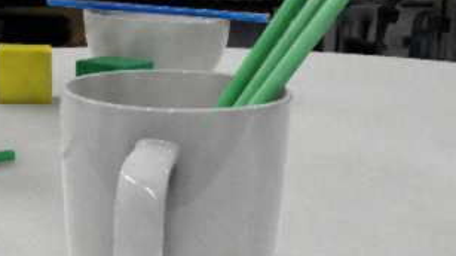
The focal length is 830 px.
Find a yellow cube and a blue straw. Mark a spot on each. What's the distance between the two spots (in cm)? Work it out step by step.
Yellow cube: at (28, 81), depth: about 77.5 cm
Blue straw: at (228, 17), depth: about 83.9 cm
Difference in the image plane: about 19.5 cm
Depth difference = 83.9 - 77.5 = 6.4 cm
Straight-line distance = sqrt(difference in the image plane^2 + depth difference^2) = sqrt(19.5^2 + 6.4^2) = 20.5 cm
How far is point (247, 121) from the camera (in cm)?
29.5
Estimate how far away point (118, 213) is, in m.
0.259
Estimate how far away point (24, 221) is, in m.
0.458
